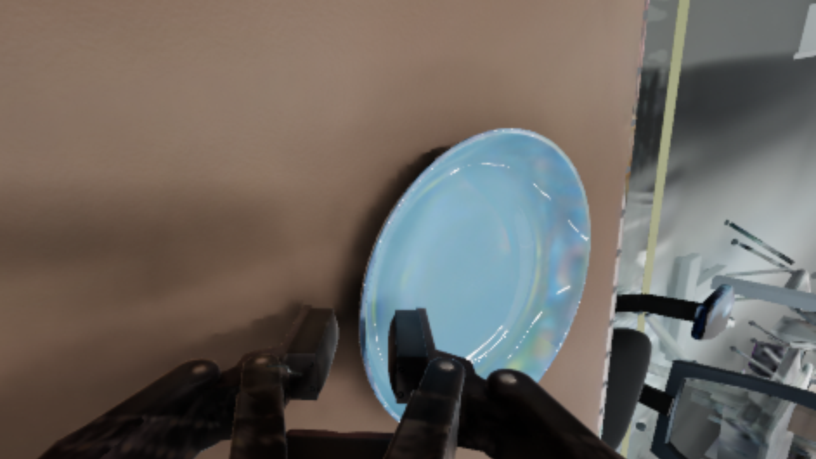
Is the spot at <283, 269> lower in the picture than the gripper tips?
No
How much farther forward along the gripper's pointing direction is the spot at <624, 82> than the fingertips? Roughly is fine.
16 cm
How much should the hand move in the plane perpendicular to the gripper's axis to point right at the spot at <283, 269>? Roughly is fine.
Left: 4 cm, up: 3 cm
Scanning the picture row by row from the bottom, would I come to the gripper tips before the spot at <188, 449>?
No
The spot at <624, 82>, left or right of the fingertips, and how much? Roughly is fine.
Right: 20 cm
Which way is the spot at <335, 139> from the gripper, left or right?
Left
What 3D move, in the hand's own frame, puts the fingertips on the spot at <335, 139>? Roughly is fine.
Left: 2 cm, up: 9 cm, forward: 2 cm
